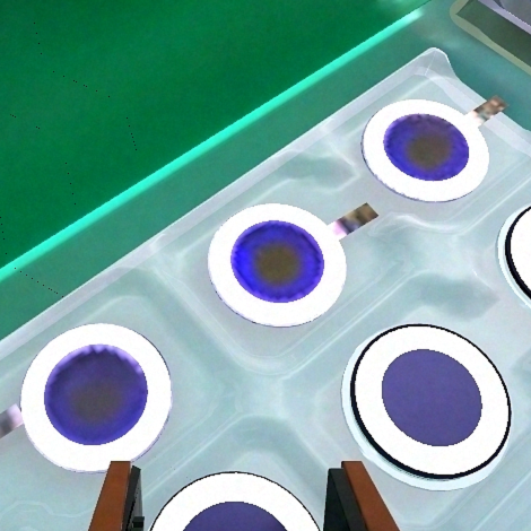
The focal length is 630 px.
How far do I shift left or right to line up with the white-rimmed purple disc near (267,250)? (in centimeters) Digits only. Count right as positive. 1.4
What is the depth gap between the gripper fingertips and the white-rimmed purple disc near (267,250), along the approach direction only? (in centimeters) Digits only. 7.5
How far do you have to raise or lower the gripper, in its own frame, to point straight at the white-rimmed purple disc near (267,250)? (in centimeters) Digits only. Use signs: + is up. 3.7
